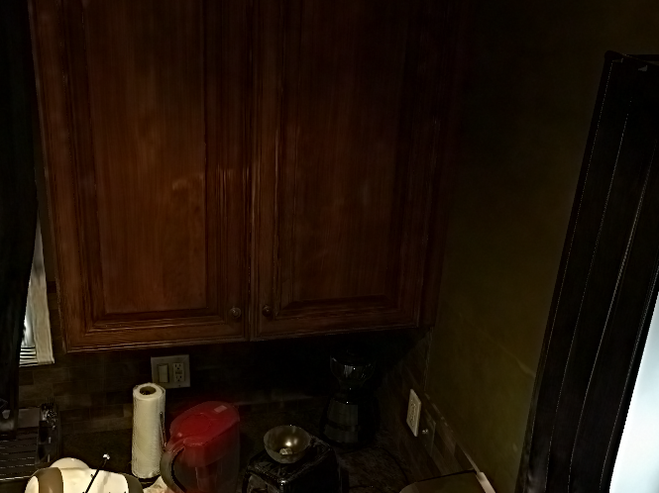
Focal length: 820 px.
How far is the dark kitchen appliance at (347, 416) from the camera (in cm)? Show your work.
Actual size ≈ 18.6 cm
Edges: (345, 449), (350, 390)
Size in pixels = √((350 - 345)² + (449 - 390)²) = 59 px
Depth = focal length · actual size / size in pixels = 820 · 18.6 / 59 = 258.5 cm
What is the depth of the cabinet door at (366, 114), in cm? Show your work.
Actual size ≈ 44.7 cm
Edges: (251, 113), (440, 116)
Size in pixels = √((440 - 251)² + (116 - 113)²) = 189 px
Depth = focal length · actual size / size in pixels = 820 · 44.7 / 189 = 193.9 cm
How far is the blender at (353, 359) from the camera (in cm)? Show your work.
Actual size ≈ 14.6 cm
Edges: (353, 341), (353, 389)
Size in pixels = 389 - 341 = 48 px
Depth = focal length · actual size / size in pixels = 820 · 14.6 / 48 = 249.4 cm
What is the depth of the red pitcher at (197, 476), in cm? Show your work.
Actual size ≈ 20.8 cm
Edges: (168, 487), (239, 461)
Size in pixels = √((239 - 168)² + (487 - 461)²) = 76 px
Depth = focal length · actual size / size in pixels = 820 · 20.8 / 76 = 224.4 cm
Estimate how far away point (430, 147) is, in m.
1.946
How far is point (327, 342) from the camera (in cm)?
258.9
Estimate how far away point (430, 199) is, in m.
2.005
